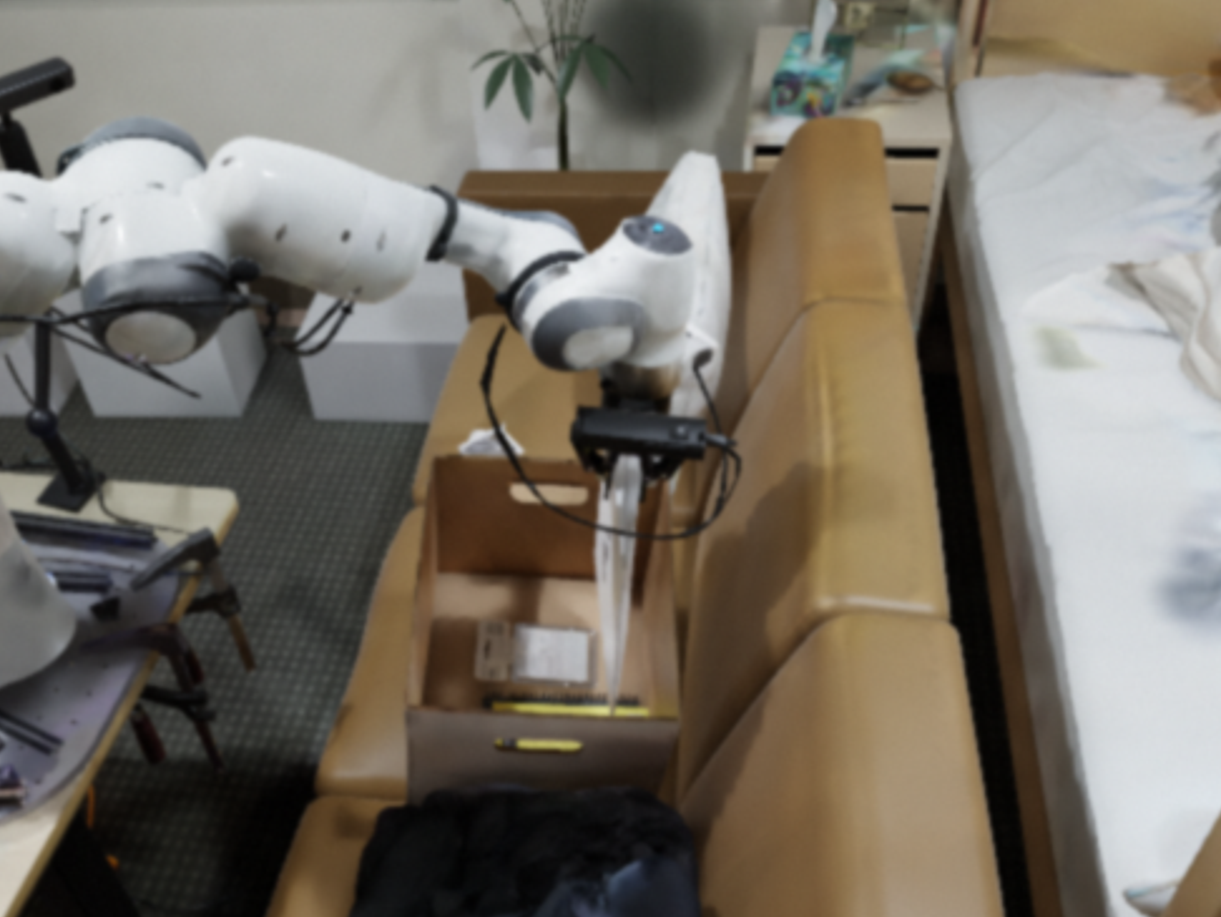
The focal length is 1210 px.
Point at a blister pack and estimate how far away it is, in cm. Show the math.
Location: (569, 644)
Edges: (477, 650), (597, 658)
Apparent span = √((597 − 477)² + (658 − 650)²) = 120 px
Physical span ≈ 16.7 cm
Distance = focal length × physical span / apparent span = 1210 × 16.7 / 120 = 168.4 cm
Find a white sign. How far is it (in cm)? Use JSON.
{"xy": [619, 586], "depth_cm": 128.1}
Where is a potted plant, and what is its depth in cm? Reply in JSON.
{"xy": [518, 79], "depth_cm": 250.1}
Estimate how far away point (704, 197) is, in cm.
197.0
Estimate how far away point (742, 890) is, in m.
1.167
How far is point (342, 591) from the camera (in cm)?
251.6
